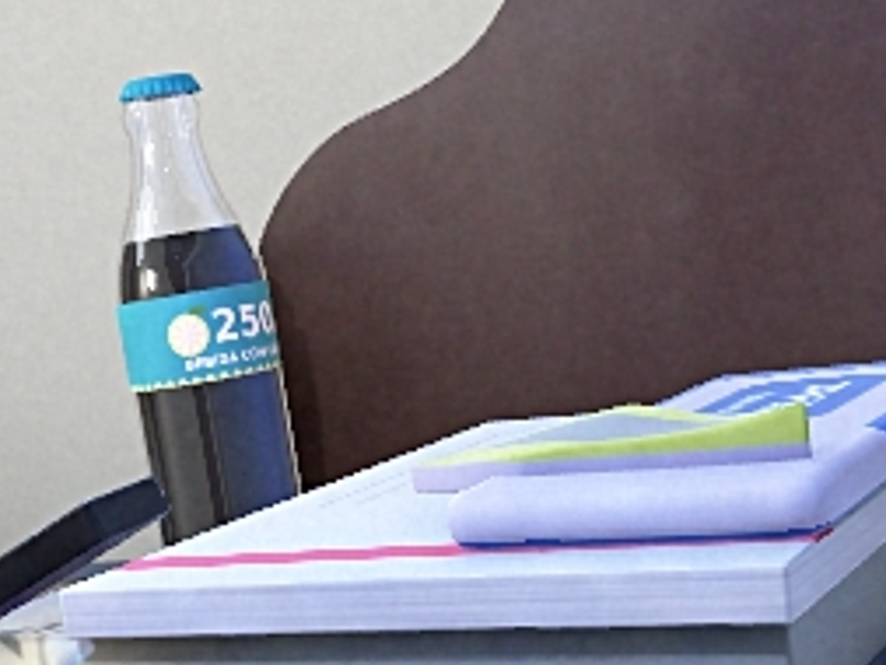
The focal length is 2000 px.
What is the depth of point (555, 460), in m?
0.445
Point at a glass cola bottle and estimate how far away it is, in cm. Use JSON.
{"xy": [190, 393], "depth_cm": 69.7}
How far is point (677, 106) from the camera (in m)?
0.658
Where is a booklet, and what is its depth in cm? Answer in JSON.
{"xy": [397, 537], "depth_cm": 47.4}
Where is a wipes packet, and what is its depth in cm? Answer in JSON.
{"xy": [709, 505], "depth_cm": 40.5}
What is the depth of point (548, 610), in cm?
40.7
